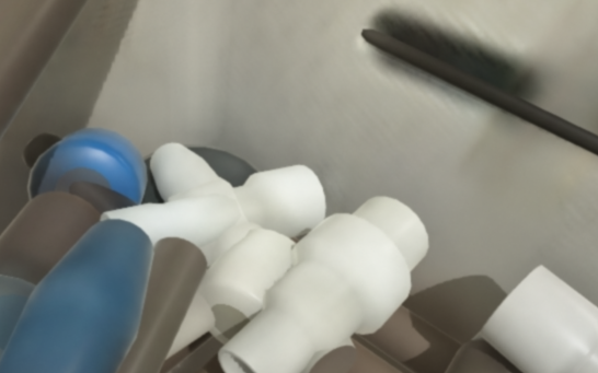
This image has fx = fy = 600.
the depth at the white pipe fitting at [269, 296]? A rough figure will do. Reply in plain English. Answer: The camera is 0.17 meters from the white pipe fitting at [269, 296].
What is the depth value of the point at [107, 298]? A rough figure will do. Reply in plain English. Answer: Its depth is about 0.12 meters.
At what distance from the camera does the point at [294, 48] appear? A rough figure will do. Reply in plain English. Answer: 0.24 meters or so.
